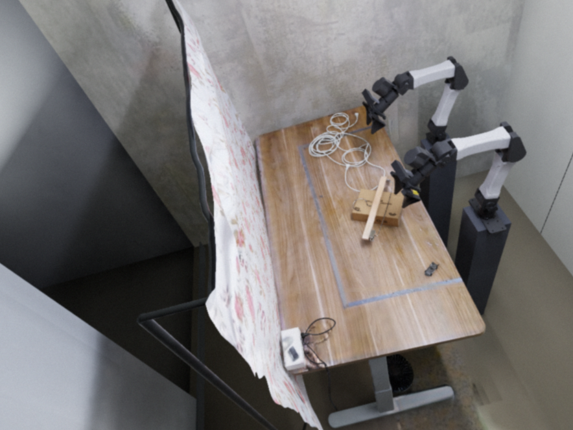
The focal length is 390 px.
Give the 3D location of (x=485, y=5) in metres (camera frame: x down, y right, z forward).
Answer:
(-1.089, 1.033, 2.018)

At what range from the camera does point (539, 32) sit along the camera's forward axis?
1.987 meters

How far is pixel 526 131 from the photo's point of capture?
2.347 metres

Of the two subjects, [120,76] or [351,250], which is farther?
[120,76]

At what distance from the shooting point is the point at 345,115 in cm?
234.6

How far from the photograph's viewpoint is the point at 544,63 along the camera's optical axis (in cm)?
201.9

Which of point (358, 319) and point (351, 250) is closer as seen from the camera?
point (358, 319)

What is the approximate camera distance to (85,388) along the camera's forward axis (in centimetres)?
139.5

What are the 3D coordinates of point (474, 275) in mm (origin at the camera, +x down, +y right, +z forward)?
(294, 917, 1905)

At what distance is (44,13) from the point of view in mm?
1777

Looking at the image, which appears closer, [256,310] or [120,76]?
[256,310]

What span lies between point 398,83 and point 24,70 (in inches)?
72.11

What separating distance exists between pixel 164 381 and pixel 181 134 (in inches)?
54.21

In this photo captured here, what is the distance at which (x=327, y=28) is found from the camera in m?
1.999

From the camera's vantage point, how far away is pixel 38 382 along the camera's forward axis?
1204 millimetres

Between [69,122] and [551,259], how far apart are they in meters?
2.954

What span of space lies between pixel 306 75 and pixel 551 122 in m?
1.346
